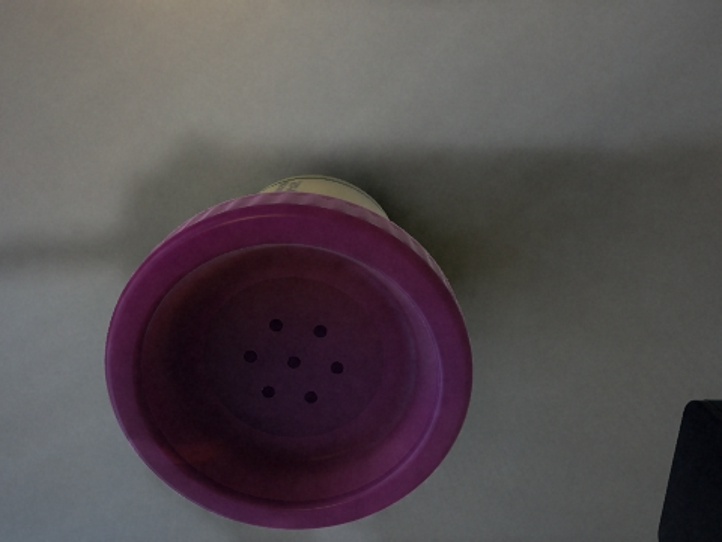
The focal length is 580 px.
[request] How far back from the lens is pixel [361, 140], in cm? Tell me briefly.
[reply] Pixel [361, 140] is at a depth of 12.4 cm.
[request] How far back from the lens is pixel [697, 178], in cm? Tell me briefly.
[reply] Pixel [697, 178] is at a depth of 12.7 cm.
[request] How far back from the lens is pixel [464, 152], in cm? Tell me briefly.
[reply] Pixel [464, 152] is at a depth of 12.5 cm.
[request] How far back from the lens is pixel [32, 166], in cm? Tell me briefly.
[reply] Pixel [32, 166] is at a depth of 12.4 cm.
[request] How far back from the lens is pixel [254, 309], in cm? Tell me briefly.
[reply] Pixel [254, 309] is at a depth of 8.4 cm.
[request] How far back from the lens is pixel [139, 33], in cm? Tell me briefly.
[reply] Pixel [139, 33] is at a depth of 11.6 cm.
